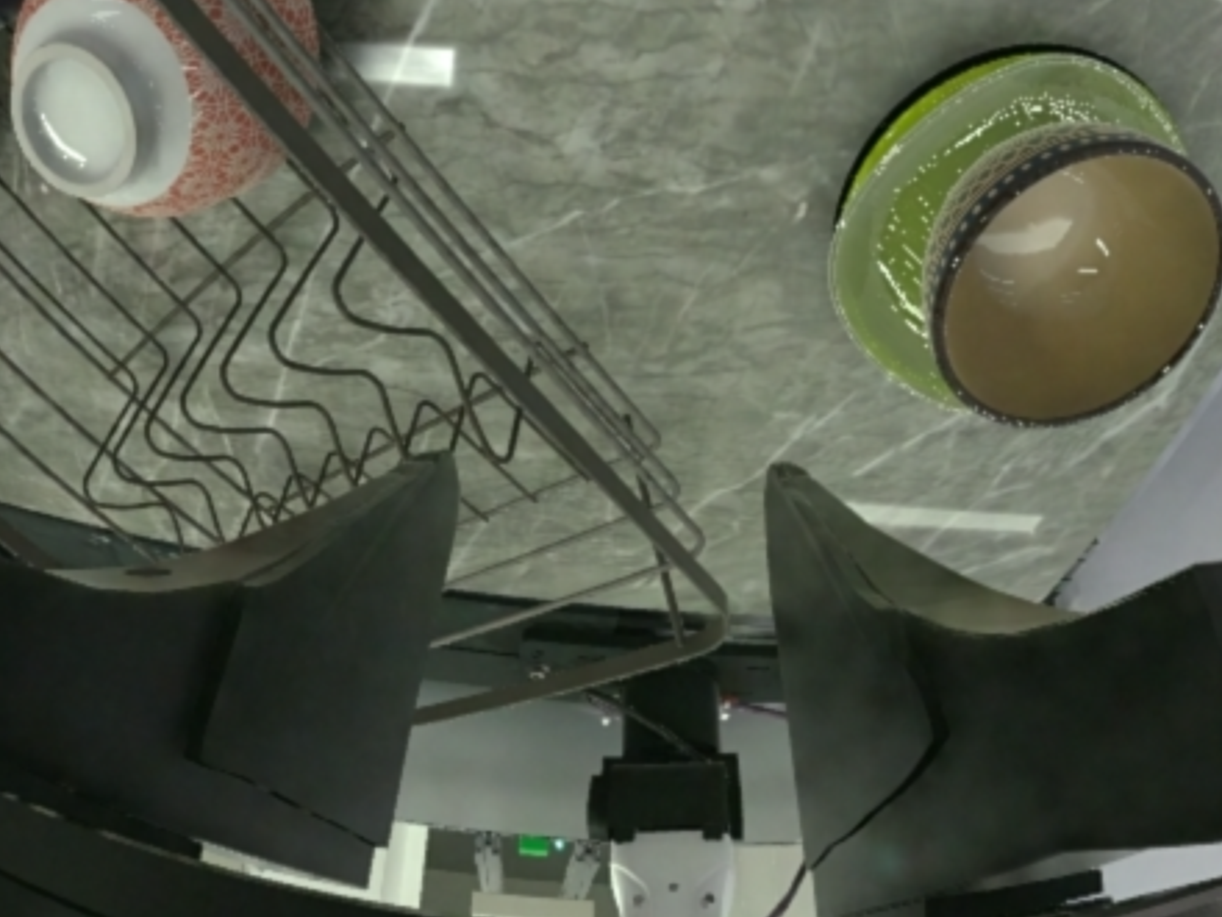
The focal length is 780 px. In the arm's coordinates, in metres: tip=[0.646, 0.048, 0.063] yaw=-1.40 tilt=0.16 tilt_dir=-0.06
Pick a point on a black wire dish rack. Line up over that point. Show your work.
Black wire dish rack: pixel (365, 218)
Where the gripper would land: (629, 100)
Gap right in the picture ≈ -0.054 m
Gap up in the picture ≈ 0.020 m (measured in the arm's xy plane; from this camera angle, the point appears below the landing spot)
Picture right, in the arm's axes = (cos(yaw), sin(yaw)) = (cos(-1.40), sin(-1.40)) = (0.170, -0.985)
Picture up, in the arm's axes = (-sin(yaw), cos(yaw)) = (0.985, 0.170)
Move = gap right × picture right + gap up × picture up = -0.054 × (0.170, -0.985) + 0.020 × (0.985, 0.170) = (0.011, 0.057) m
Goal = tip + move = (0.646, 0.048) + (0.011, 0.057) = (0.657, 0.105) m
Distance to move = √(0.011² + 0.057²) = 0.058 m
Lined up to begin with (within 0.02 m)? 0.058 ≥ 0.02, so no
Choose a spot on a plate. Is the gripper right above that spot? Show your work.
Plate: pixel (998, 51)
Where the gripper would land: (629, 100)
Gap right in the picture ≈ 0.123 m
Gap up in the picture ≈ 0.031 m
Picture right, in the arm's axes = (cos(yaw), sin(yaw)) = (cos(-1.40), sin(-1.40)) = (0.170, -0.985)
Picture up, in the arm's axes = (-sin(yaw), cos(yaw)) = (0.985, 0.170)
Move = gap right × picture right + gap up × picture up = 0.123 × (0.170, -0.985) + 0.031 × (0.985, 0.170) = (0.051, -0.116) m
Goal = tip + move = (0.646, 0.048) + (0.051, -0.116) = (0.697, -0.068) m
Distance to move = √(0.051² + (-0.116)²) = 0.127 m
Lined up (within 0.02 m)? 0.127 ≥ 0.02, so no
